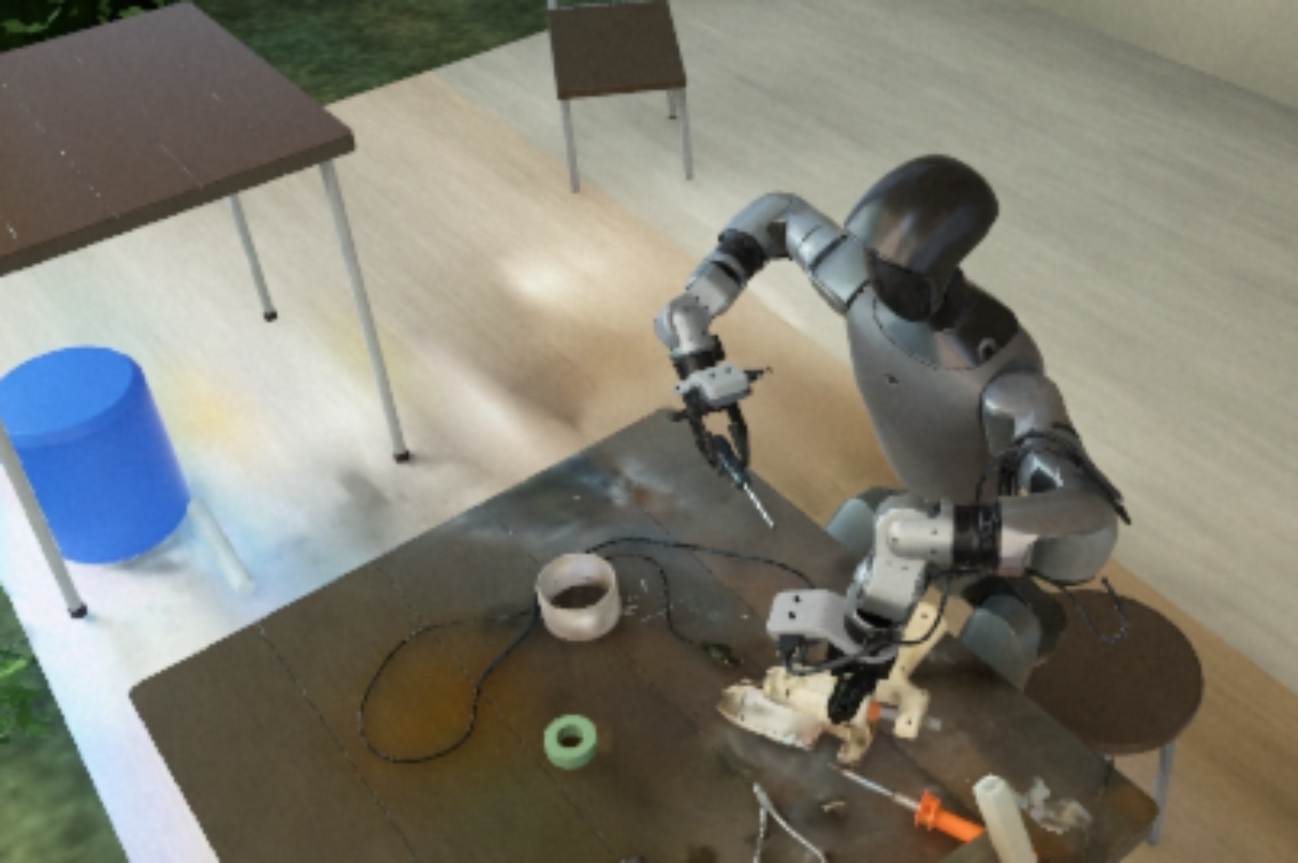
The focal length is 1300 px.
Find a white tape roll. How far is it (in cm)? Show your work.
Pixel: (549, 581)
Endpoints: (579, 553), (579, 640)
Apparent size = 640 - 553 = 87 px
Real size: about 10.2 cm
Depth = focal length * real size / apparent size = 1300 * 10.2 / 87 = 152.4 cm
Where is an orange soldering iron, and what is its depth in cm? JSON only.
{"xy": [967, 832], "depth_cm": 120.2}
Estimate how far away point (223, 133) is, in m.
2.324
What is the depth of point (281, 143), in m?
2.290
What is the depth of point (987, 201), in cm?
118.9
